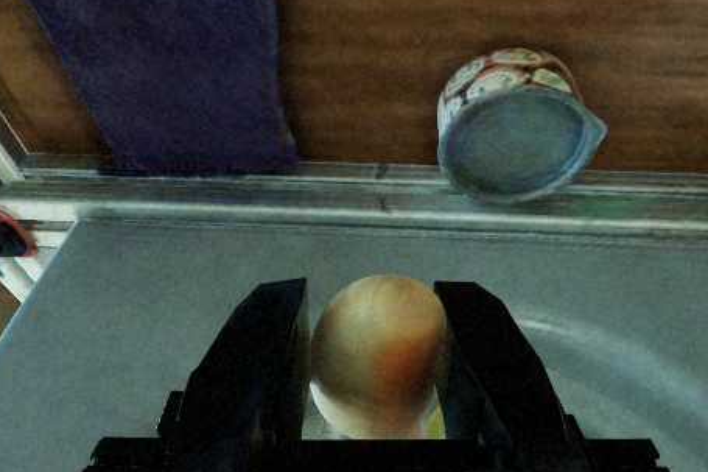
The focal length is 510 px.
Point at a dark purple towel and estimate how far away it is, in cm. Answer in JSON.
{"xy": [137, 21], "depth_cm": 21.2}
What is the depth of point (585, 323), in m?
0.21
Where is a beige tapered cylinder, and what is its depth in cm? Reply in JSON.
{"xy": [380, 335], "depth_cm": 10.2}
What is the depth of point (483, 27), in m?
0.22
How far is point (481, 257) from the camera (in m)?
0.24
